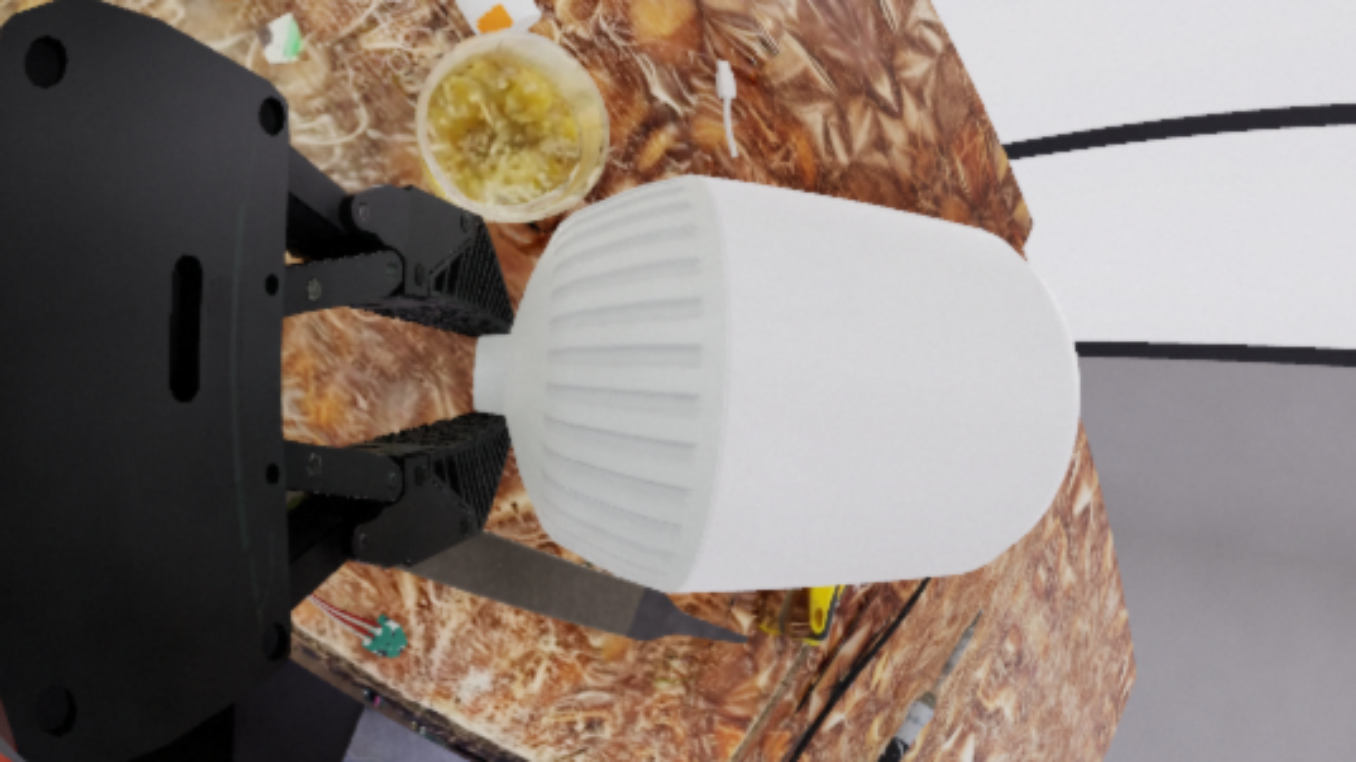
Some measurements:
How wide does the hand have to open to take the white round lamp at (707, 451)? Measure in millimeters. 108 millimetres
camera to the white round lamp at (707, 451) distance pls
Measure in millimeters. 137 millimetres
